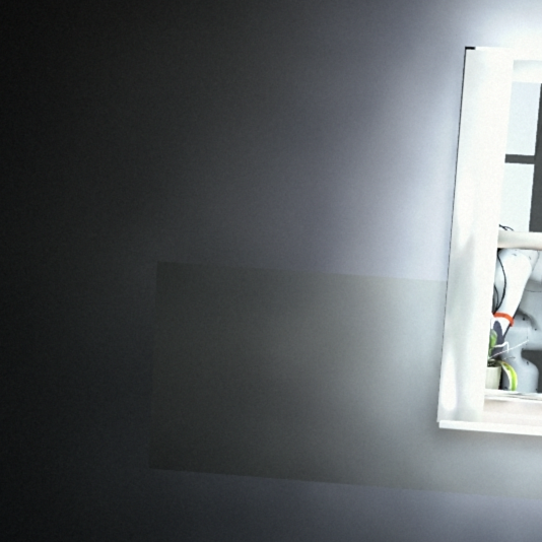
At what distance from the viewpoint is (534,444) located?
3.524 metres

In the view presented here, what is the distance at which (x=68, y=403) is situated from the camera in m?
3.625

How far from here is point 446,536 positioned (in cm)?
358.3

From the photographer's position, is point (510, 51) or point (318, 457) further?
point (318, 457)

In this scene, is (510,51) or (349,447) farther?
(349,447)

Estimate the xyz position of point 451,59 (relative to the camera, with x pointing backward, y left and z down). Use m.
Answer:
(-3.400, -0.428, -0.503)

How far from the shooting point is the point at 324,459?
3583 mm

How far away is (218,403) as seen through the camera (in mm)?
3587

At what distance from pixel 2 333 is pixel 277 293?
27.77 inches

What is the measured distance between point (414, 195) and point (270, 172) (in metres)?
0.354

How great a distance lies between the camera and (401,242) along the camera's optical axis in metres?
3.479

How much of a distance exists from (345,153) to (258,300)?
1.386 feet

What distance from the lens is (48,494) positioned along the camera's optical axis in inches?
144.45

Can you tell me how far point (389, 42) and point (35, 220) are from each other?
38.40 inches

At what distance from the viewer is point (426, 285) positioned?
3489 millimetres

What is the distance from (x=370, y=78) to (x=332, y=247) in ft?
1.371

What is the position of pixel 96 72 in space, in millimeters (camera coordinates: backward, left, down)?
(-3487, 423, -482)

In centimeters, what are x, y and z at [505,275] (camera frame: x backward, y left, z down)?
(-402.5, -66.2, 1.3)

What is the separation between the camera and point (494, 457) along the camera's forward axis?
3539 mm

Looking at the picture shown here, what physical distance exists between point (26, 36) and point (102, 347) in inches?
31.05
